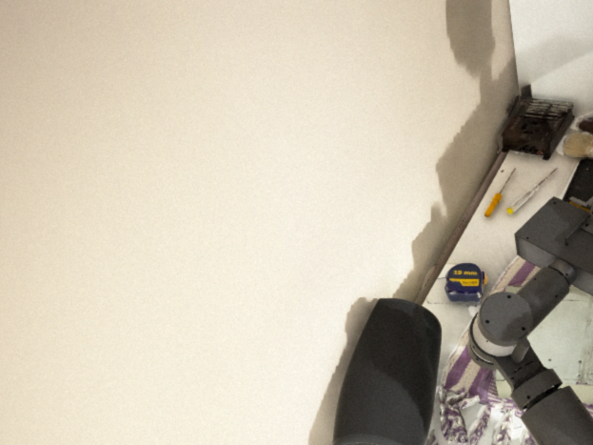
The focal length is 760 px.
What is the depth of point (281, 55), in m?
0.840
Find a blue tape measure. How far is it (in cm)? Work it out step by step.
Location: (457, 290)
Edges: (446, 281), (486, 284)
Span in pixels = sqrt((486 - 446)^2 + (284 - 281)^2) = 40 px
Real span: about 6.4 cm
Distance from the camera = focal length * real span / span in pixels = 760 * 6.4 / 40 = 121.6 cm
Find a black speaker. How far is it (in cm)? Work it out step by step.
Location: (398, 332)
Edges: (343, 379), (434, 399)
Span in pixels = sqrt((434 - 343)^2 + (399 - 379)^2) = 93 px
Real span: about 13.0 cm
Distance from the camera = focal length * real span / span in pixels = 760 * 13.0 / 93 = 106.2 cm
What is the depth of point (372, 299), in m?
1.157
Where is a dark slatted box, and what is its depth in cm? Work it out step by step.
Location: (525, 133)
Edges: (507, 125), (563, 135)
Span in pixels = sqrt((563 - 507)^2 + (135 - 125)^2) = 57 px
Real span: about 10.5 cm
Distance from the camera = focal length * real span / span in pixels = 760 * 10.5 / 57 = 140.0 cm
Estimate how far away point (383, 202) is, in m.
1.117
